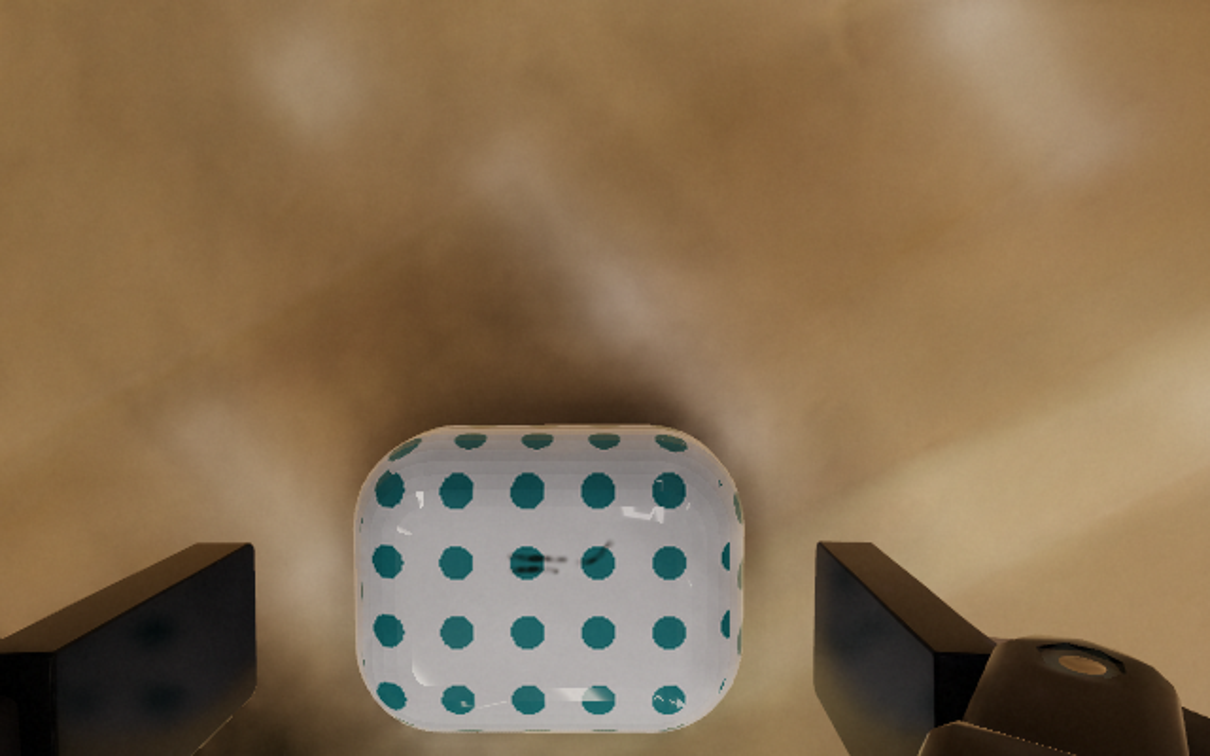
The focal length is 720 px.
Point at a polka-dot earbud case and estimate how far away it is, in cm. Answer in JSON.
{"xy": [535, 607], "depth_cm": 10.4}
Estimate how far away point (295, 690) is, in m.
0.137
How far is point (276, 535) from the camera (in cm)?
13.6
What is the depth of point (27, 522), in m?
0.136
